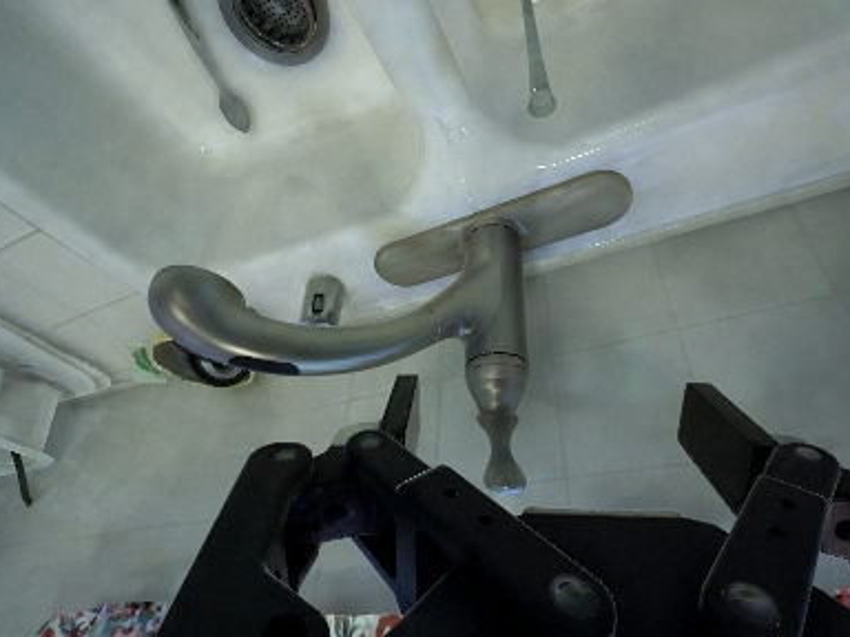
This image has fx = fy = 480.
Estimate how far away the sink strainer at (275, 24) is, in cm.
53.1
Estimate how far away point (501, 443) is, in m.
0.33
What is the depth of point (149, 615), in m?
0.35
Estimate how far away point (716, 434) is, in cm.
13.5
